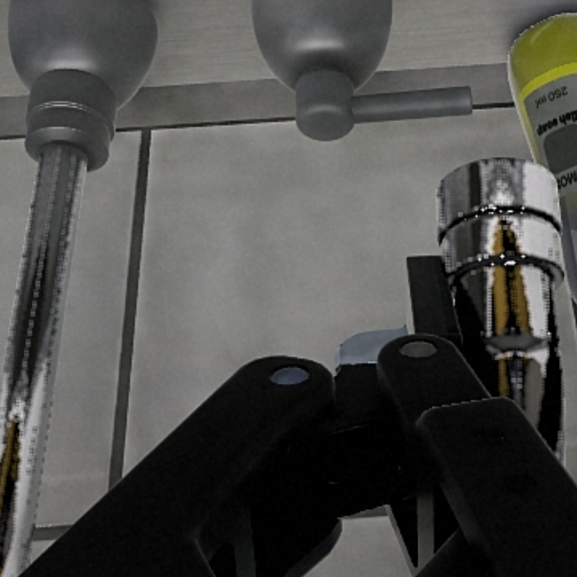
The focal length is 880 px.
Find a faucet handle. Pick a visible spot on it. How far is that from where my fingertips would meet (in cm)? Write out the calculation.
Where the fingertips would meet: pixel (527, 298), depth ~ 17.2 cm
Faucet handle: pixel (339, 113), depth ~ 34.0 cm
Forward = object depth - fingertip depth = 34.0 - 17.2 = 16.8 cm
Right of the fingertips ~ -5.0 cm
Down from the fingertips ~ -6.5 cm
Straight-line distance = sqrt(forward**2 + right**2 + down**2) = sqrt(16.8**2 + (-5.0)**2 + (-6.5)**2) = 18.7 cm
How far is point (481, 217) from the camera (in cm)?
15.2
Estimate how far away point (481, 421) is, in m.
0.099
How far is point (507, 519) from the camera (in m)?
0.083
